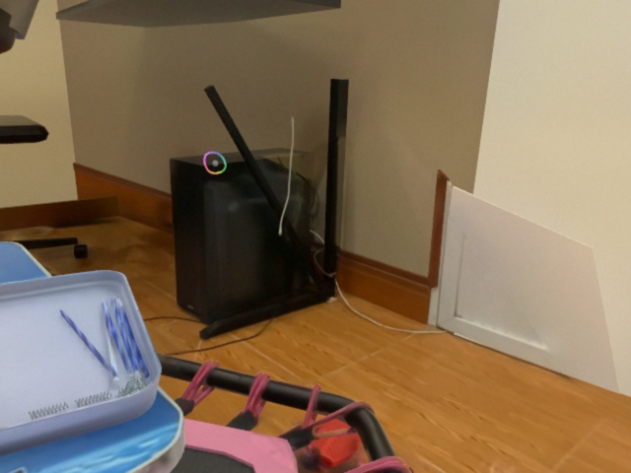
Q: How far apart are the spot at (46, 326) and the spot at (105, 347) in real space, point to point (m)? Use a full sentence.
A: From the spot at (46, 326) to the spot at (105, 347) it is 0.058 metres.
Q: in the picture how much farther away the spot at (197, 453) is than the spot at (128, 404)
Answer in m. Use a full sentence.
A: Taking the spot at (128, 404) as the reference, the spot at (197, 453) is farther away by 0.303 metres.
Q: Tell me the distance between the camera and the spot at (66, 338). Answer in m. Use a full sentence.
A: The spot at (66, 338) lies at roughly 0.339 metres from the camera.
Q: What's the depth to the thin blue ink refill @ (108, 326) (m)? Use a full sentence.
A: The camera sees the thin blue ink refill @ (108, 326) at a depth of 0.346 metres.
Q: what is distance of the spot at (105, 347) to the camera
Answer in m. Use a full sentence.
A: From where the picture was taken, the spot at (105, 347) is about 0.330 metres away.
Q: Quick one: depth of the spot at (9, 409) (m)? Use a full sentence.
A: Along the camera's viewing axis, the spot at (9, 409) is 0.267 metres out.
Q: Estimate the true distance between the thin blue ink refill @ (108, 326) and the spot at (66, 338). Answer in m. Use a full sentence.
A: From the thin blue ink refill @ (108, 326) to the spot at (66, 338) it is 0.028 metres.
